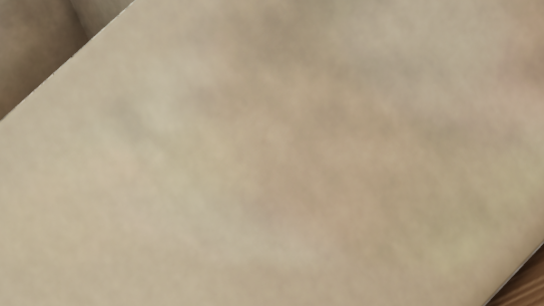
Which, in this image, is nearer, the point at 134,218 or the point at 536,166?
the point at 134,218

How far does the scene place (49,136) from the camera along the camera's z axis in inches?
20.00

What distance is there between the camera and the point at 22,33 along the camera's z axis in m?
0.724

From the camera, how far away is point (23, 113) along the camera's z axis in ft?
1.659

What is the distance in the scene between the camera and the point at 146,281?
1.699ft

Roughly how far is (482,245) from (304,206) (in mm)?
46

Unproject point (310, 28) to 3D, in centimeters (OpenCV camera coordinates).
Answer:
(0.8, -2.7, 53.5)

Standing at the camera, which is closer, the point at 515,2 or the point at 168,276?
the point at 168,276

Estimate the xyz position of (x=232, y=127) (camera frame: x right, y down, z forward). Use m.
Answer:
(-0.008, -0.005, 0.526)

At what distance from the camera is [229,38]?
20.71 inches

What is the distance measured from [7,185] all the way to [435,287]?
103 mm

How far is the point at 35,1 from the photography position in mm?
726

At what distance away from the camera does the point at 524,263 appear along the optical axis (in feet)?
1.842

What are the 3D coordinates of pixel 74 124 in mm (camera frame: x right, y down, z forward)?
(-41, -6, 510)

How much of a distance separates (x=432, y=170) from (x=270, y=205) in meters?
0.041

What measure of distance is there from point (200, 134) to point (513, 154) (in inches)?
3.06

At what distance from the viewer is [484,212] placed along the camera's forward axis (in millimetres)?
555

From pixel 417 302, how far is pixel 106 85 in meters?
0.088

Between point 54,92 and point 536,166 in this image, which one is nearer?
point 54,92

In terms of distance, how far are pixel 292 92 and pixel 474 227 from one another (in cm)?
5.4

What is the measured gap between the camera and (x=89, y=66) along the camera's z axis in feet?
1.679
